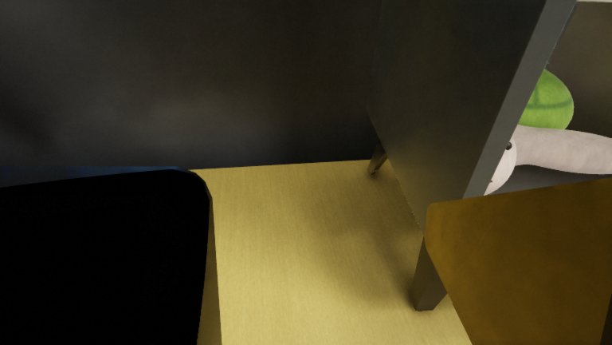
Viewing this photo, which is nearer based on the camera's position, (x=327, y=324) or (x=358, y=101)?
(x=327, y=324)

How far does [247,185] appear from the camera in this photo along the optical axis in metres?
0.540

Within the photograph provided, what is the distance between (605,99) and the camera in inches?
15.34

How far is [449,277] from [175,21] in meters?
0.510

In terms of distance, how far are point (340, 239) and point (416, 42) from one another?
0.271 metres

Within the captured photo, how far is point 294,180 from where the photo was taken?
554mm

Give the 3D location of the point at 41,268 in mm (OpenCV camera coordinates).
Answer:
(-15, 6, 18)

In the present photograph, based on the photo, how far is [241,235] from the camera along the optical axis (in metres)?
0.448

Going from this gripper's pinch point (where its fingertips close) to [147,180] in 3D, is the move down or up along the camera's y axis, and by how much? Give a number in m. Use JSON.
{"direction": "up", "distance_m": 0.016}

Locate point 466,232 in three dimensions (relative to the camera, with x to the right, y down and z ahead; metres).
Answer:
(0.040, 0.015, 0.076)

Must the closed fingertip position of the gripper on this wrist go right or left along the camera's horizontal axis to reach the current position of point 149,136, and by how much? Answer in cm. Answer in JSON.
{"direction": "left", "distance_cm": 28.8}

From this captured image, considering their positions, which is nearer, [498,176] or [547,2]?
[547,2]

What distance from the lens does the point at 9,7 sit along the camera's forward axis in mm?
407

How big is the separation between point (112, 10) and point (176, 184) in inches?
21.38

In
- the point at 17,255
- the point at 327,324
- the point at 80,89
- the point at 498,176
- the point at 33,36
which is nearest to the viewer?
the point at 17,255

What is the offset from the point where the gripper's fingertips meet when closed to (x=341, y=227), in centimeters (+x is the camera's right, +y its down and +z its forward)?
(6.0, 6.5, 36.6)

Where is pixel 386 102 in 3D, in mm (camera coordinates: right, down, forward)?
(106, -92, 409)

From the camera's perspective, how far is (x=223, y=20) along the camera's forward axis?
477mm

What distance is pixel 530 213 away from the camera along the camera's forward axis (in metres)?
0.056

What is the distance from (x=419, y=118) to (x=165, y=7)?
391mm

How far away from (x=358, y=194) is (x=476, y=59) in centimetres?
33.9

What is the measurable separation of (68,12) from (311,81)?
377mm

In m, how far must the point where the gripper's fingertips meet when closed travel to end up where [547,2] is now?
0.169

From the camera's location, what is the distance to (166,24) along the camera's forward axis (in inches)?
18.18

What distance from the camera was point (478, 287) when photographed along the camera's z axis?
0.072m

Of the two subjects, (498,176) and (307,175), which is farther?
(307,175)

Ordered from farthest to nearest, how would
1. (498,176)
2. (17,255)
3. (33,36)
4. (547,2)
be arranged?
(33,36)
(498,176)
(547,2)
(17,255)
